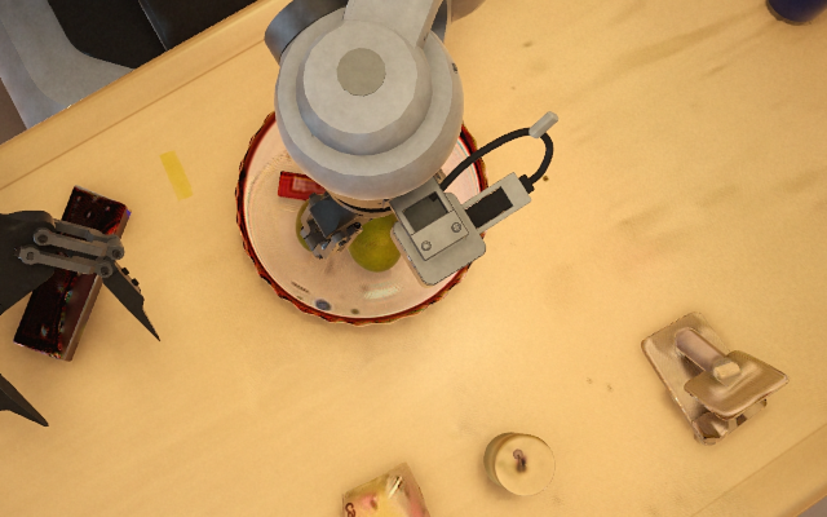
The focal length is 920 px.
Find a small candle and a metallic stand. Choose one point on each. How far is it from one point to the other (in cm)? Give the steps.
Small candle: pixel (518, 468), depth ≈ 75.4 cm
Metallic stand: pixel (706, 398), depth ≈ 77.1 cm
Difference across the image ≈ 16.8 cm
Depth difference = 77.1 − 75.4 = 1.7 cm
Distance = √(difference across the image² + depth difference²) = √(16.8² + 1.7²) = 16.9 cm
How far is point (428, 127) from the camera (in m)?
0.430
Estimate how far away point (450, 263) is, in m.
0.515
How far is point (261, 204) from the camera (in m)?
0.835
